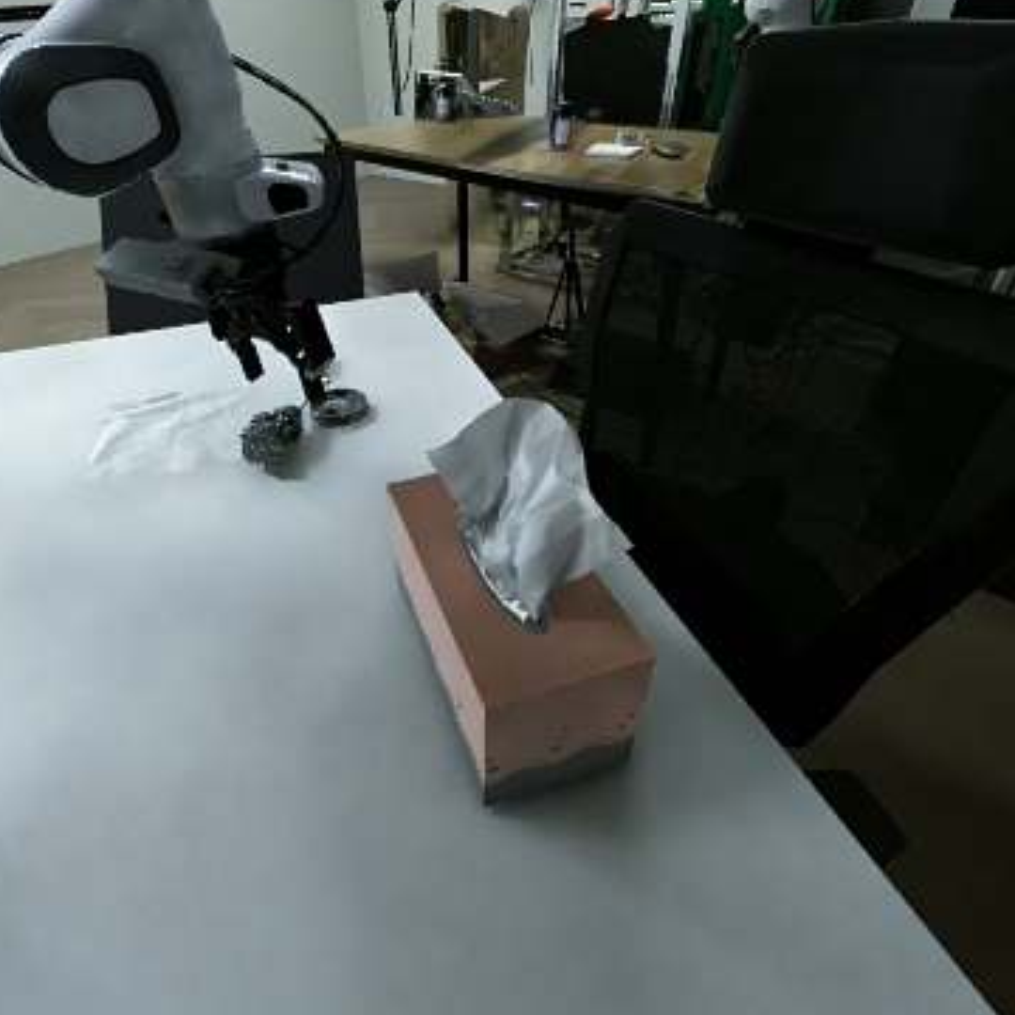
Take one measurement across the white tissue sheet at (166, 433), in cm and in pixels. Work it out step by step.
Physical span ≈ 18.7 cm
Endpoints: (96, 445), (239, 421)
Span in pixels = √((239 - 96)² + (445 - 421)²) = 145 px
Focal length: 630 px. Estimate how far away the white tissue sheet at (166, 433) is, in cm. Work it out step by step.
Distance = focal length × physical span / span in pixels = 630 × 18.7 / 145 = 81.2 cm
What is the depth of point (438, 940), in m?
0.384
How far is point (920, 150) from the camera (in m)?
0.434
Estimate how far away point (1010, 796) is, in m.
1.125
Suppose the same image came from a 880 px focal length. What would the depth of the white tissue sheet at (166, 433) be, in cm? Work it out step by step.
Distance = focal length × physical span / span in pixels = 880 × 18.7 / 145 = 113.5 cm
